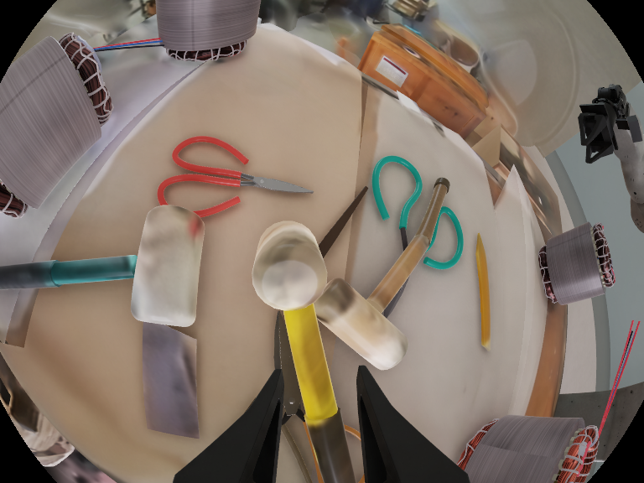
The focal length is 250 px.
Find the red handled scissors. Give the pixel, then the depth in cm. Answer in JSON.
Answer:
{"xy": [229, 148], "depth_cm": 23.0}

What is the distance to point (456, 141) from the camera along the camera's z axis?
400 millimetres

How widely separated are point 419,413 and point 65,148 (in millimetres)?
429

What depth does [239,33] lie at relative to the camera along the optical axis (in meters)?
0.25

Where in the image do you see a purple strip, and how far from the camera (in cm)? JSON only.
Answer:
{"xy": [177, 359], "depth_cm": 15.4}

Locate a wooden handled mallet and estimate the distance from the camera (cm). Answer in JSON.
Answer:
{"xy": [350, 308], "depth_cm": 17.7}

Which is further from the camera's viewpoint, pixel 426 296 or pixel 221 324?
pixel 426 296

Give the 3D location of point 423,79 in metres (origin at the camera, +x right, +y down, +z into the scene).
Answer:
(0.623, -1.001, 1.208)

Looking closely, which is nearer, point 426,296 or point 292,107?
point 426,296

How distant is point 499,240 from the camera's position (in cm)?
33.8

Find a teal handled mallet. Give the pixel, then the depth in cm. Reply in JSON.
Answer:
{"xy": [154, 276], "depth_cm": 13.0}

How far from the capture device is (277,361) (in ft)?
0.59

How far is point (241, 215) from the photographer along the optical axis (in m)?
0.22

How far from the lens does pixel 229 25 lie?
8.96 inches

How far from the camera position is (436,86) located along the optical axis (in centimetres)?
121.3

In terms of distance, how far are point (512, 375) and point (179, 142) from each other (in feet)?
1.72

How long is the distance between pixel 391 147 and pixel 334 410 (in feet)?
1.05

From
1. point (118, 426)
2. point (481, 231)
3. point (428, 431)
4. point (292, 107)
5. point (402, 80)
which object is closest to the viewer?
point (118, 426)

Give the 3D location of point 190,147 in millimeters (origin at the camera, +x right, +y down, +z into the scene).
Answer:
(-139, -100, 224)

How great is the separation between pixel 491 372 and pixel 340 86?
47.7 cm

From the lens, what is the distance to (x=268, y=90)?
28.9 cm
